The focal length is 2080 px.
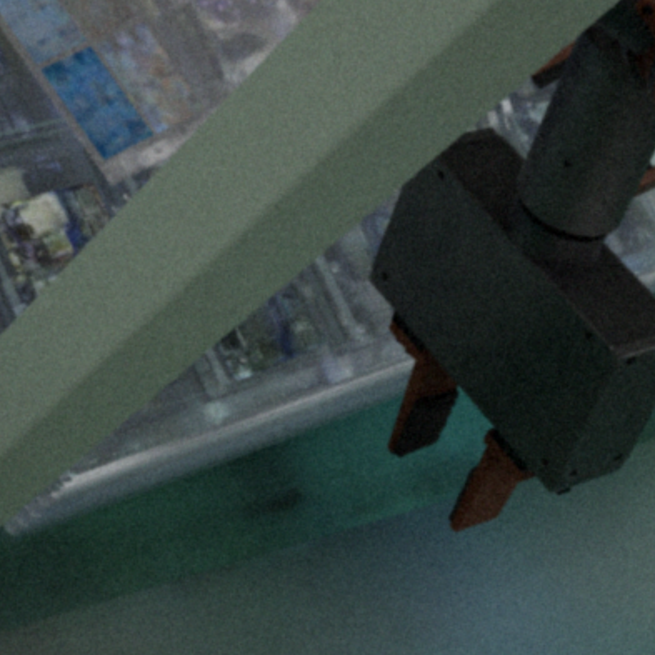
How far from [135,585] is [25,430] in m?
0.359

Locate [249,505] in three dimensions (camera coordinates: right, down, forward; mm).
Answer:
(-40, 92, 1077)

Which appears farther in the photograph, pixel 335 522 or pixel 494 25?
pixel 335 522

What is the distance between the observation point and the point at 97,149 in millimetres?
1012

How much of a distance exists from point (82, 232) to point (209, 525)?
167mm

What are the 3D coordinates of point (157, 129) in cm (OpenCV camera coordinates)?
(-8.4, -9.8, 103.5)

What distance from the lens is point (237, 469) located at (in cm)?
108.2

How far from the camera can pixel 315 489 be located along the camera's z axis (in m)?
1.101

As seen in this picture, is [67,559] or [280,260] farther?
[67,559]

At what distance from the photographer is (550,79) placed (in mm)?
1181

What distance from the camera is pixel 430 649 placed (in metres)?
1.098

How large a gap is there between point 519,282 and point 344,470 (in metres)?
0.262

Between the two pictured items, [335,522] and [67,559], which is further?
[335,522]

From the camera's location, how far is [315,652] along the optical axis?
1.063 meters

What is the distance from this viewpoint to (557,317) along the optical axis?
0.867 metres

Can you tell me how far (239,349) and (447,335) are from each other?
136 mm

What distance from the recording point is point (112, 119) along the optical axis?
102.3 centimetres

